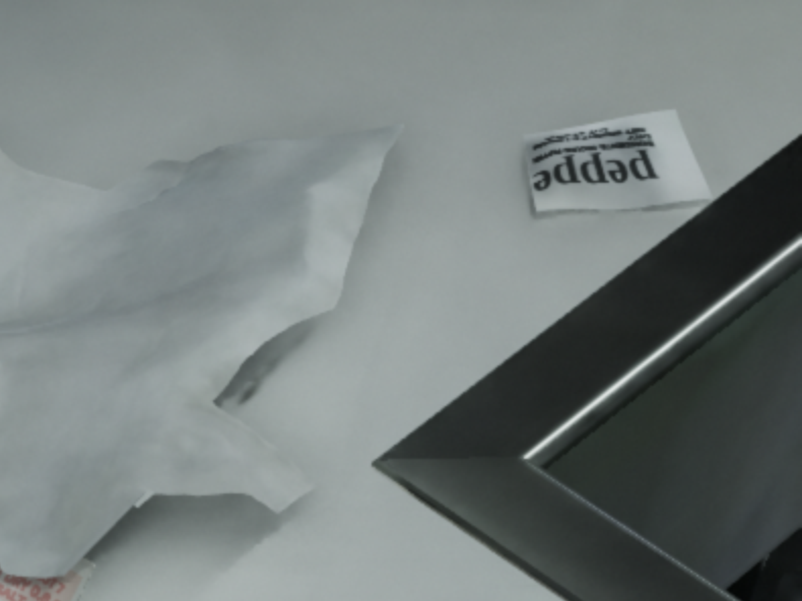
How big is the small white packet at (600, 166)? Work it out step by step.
Real size: about 2.8 cm
Edge pixels: (530, 177), (692, 154)
Apparent size = sqrt((692 - 530)^2 + (177 - 154)^2) = 164 px
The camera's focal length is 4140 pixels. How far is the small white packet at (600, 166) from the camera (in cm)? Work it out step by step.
Depth = focal length * real size / apparent size = 4140 * 2.8 / 164 = 70.7 cm
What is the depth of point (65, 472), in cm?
65.7
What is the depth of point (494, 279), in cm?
69.8
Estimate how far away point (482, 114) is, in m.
0.73
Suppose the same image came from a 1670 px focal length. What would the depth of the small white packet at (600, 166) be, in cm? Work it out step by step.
Depth = focal length * real size / apparent size = 1670 * 2.8 / 164 = 28.5 cm
